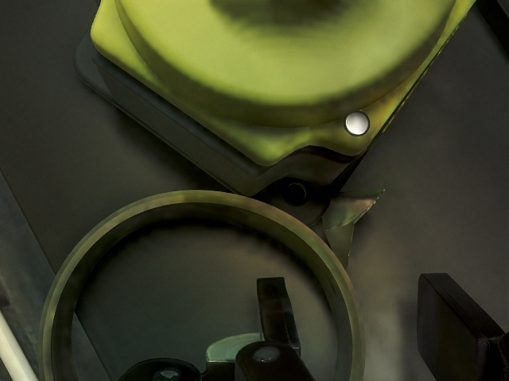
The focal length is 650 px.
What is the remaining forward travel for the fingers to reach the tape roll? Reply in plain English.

The forward offset of the tape roll from the gripper's fingertips along the gripper's axis is 1.2 centimeters.

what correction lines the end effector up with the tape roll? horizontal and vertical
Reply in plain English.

In its own frame, the gripper should go toward the tape roll by 2.1 centimeters left and 2.0 centimeters up.

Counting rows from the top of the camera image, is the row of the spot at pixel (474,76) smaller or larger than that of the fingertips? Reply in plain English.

The row number is smaller for the spot at pixel (474,76).

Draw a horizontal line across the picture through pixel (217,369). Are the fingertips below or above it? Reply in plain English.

In the picture, the fingertips are above pixel (217,369).

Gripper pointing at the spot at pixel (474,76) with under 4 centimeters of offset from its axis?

No

